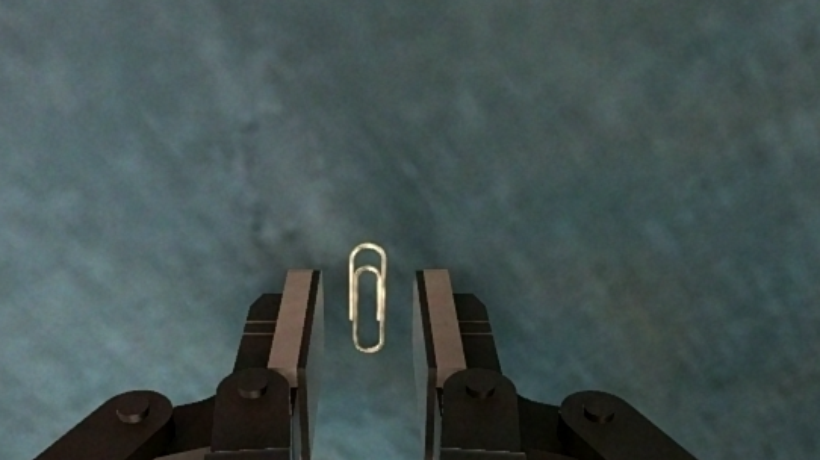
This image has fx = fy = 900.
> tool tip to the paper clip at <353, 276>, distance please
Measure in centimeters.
Looks like 1.5cm.
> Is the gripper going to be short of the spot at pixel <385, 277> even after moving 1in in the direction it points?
No.
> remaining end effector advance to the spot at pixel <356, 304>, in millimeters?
That'd be 14mm.
